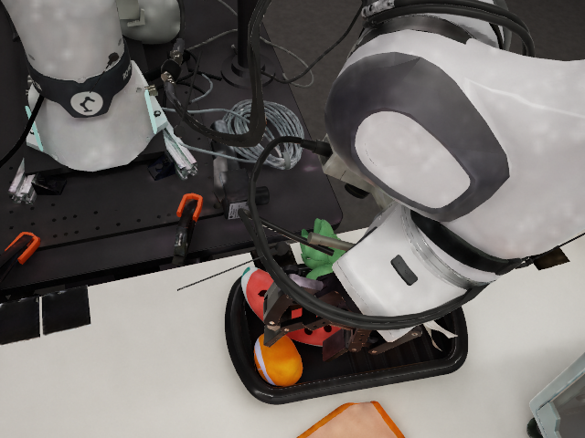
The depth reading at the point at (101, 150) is 74.3 cm.
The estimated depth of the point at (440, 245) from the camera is 36.9 cm.
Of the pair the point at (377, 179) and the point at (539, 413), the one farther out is the point at (539, 413).
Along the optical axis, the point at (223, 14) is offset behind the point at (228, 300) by 42.8 cm.
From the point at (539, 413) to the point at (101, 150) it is 58.4 cm.
